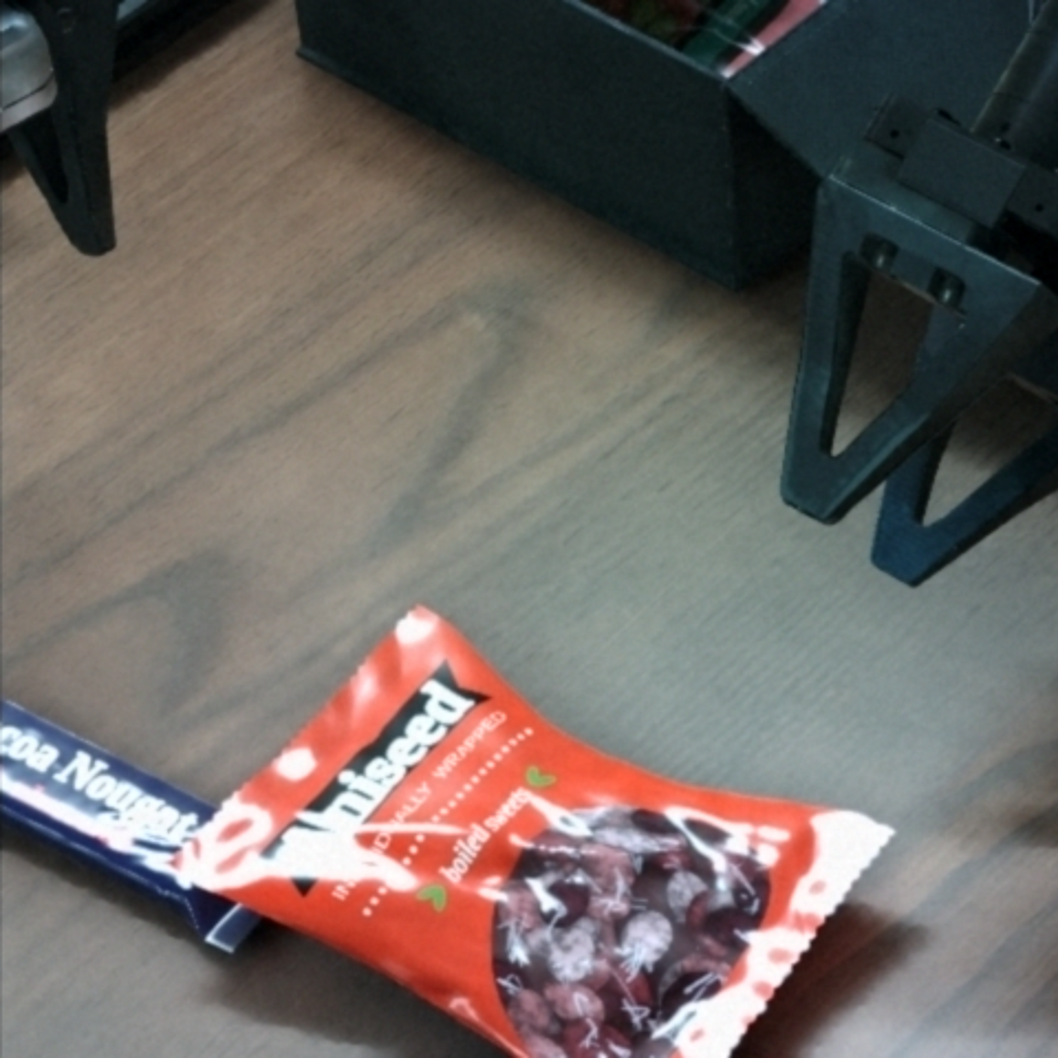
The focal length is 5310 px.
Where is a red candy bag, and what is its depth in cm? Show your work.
Location: (622, 900)
Edge pixels: (290, 747), (780, 980)
Span in the image = sqrt((780 - 290)^2 + (980 - 747)^2) = 543 px
True span: about 14.6 cm
Distance from the camera = focal length * true span / span in the image = 5310 * 14.6 / 543 = 142.8 cm
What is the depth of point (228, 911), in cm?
136.4
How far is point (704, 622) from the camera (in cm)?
143.6
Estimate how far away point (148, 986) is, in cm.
135.5
